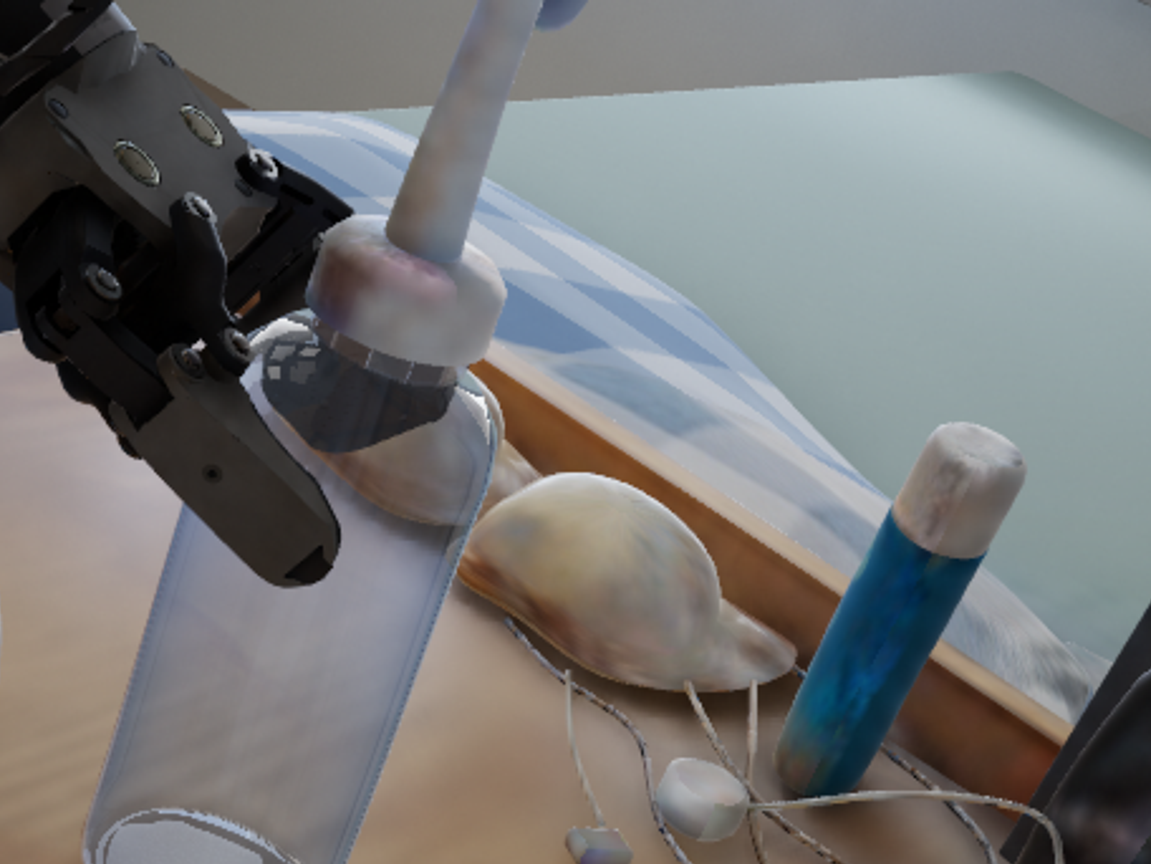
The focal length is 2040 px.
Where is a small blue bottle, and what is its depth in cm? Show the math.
Pixel: (856, 683)
Edge pixels: (825, 633), (913, 681)
Span in the image = √((913 − 825)² + (681 − 633)²) = 100 px
Real span ≈ 3.1 cm
Depth = focal length × real span / span in the image = 2040 × 3.1 / 100 = 63.2 cm
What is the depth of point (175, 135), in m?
0.465
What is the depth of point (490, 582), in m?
0.697
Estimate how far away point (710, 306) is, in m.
1.428
